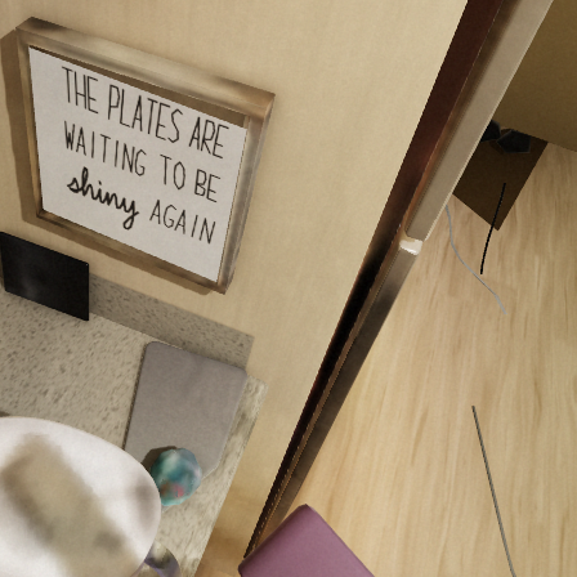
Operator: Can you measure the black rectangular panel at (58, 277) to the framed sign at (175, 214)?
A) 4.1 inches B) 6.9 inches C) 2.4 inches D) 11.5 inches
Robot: D) 11.5 inches
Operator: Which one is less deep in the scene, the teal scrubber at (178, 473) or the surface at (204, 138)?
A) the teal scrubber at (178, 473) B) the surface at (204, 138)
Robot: B) the surface at (204, 138)
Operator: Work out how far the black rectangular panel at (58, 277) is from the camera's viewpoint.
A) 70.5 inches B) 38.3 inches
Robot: B) 38.3 inches
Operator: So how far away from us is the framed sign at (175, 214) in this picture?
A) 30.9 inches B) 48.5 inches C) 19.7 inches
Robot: A) 30.9 inches
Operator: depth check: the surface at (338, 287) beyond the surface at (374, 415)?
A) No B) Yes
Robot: A) No
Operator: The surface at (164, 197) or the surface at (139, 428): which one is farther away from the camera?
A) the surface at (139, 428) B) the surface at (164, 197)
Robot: A) the surface at (139, 428)
